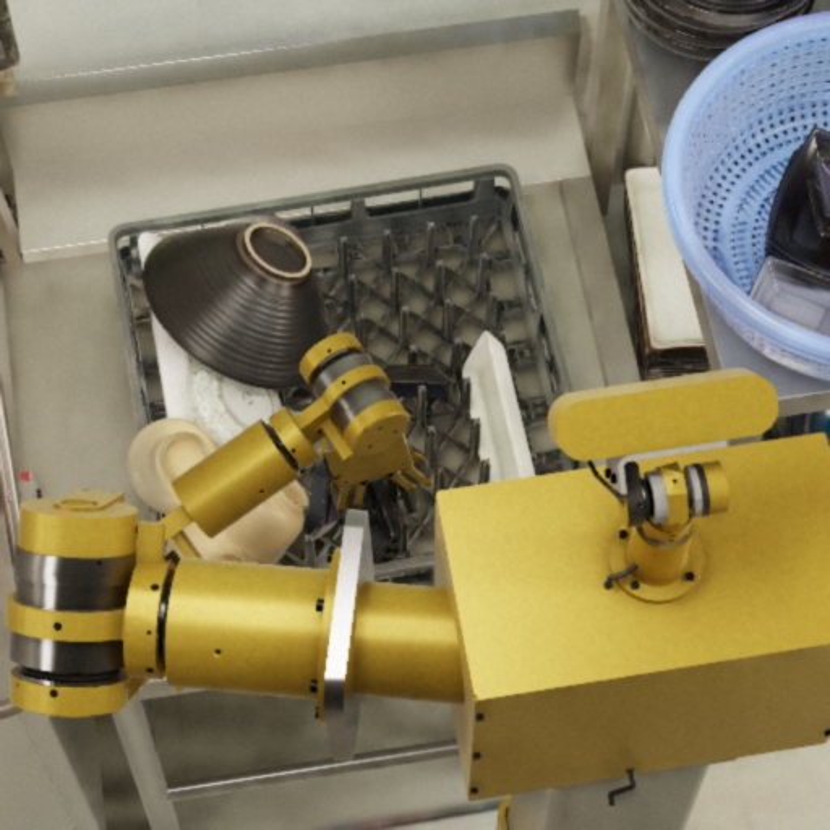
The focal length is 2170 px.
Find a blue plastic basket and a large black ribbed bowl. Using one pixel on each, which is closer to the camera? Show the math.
Blue plastic basket: at (705, 130), depth ≈ 212.5 cm
Large black ribbed bowl: at (200, 287), depth ≈ 239.5 cm
Comparison: 212.5 < 239.5
Answer: blue plastic basket
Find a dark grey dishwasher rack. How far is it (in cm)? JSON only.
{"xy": [341, 229], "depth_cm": 259.5}
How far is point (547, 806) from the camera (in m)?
1.97
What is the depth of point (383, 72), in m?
2.60
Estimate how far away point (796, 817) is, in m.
3.14
